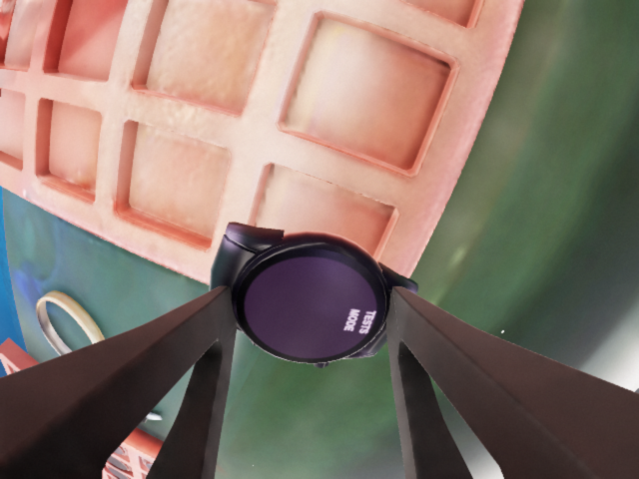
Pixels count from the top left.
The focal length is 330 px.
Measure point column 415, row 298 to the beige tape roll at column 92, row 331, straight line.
Estimated: 0.249 m.

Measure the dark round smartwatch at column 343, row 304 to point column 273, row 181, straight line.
Estimated: 0.073 m.

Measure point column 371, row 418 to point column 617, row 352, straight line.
Estimated: 0.213 m.

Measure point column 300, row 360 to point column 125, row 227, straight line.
Estimated: 0.111 m.

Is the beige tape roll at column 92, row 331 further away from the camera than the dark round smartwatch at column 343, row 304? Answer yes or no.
yes

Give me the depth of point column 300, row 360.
I'd say 0.091 m.

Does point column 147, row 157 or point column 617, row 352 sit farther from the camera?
Point column 617, row 352, it's more distant.

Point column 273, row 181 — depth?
Close to 0.136 m.

